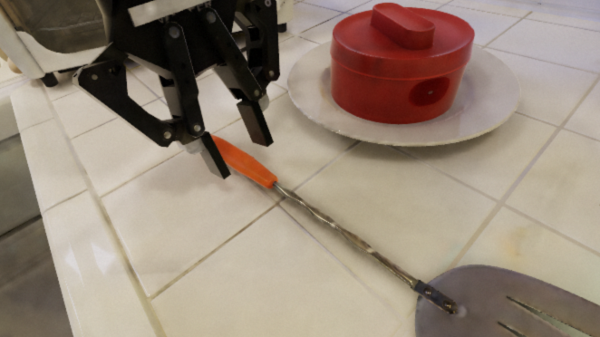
[request] Would you say the red lidded container is wider than 3 inches?
(A) No
(B) Yes
[reply] B
[request] Next: the red lidded container or the white plate at (488, 101), which is closer to the camera?
(A) the red lidded container
(B) the white plate
[reply] A
[request] From the white plate at (488, 101), how far is the red lidded container at (426, 58)?
(A) 0.4 inches
(B) 1.7 inches
(C) 3.3 inches
(D) 0.8 inches
[reply] C
